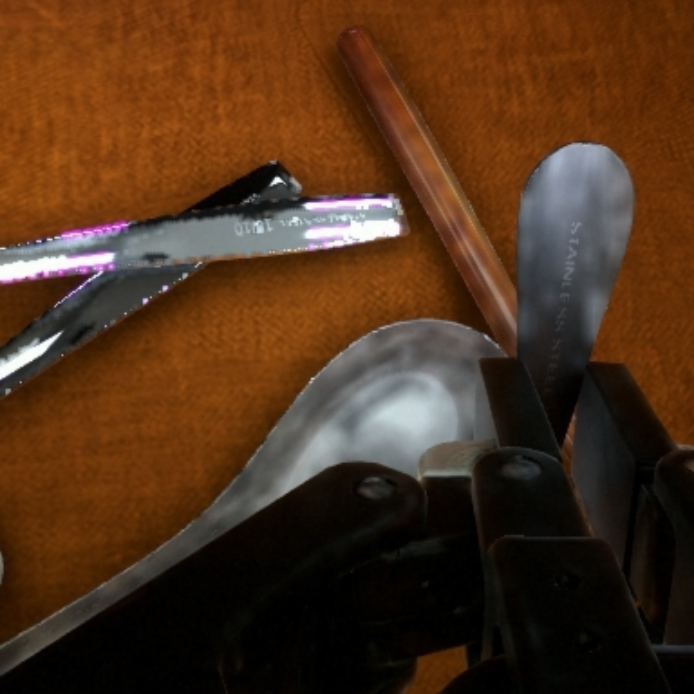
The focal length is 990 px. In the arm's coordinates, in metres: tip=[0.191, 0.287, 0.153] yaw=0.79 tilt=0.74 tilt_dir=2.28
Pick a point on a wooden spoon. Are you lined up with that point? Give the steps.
Wooden spoon: pixel (411, 152)
Going straight down, the gripper lands at: (473, 496)
Offset right in the picture ≈ -0.014 m
Offset up in the picture ≈ 0.088 m
Picture right, in the arm's axes = (cos(yaw), sin(yaw)) = (cos(0.79), sin(0.79)) = (0.704, 0.710)
Picture up, in the arm's axes = (-sin(yaw), cos(yaw)) = (-0.710, 0.704)
Move = offset right × picture right + offset up × picture up = -0.014 × (0.704, 0.710) + 0.088 × (-0.710, 0.704) = (-0.072, 0.052) m
New position = tip + move = (0.191, 0.287) + (-0.072, 0.052) = (0.119, 0.339) m
Distance to move = √((-0.072)² + 0.052²) = 0.089 m
Lined up (within 0.02 m)? 0.089 ≥ 0.02, so no
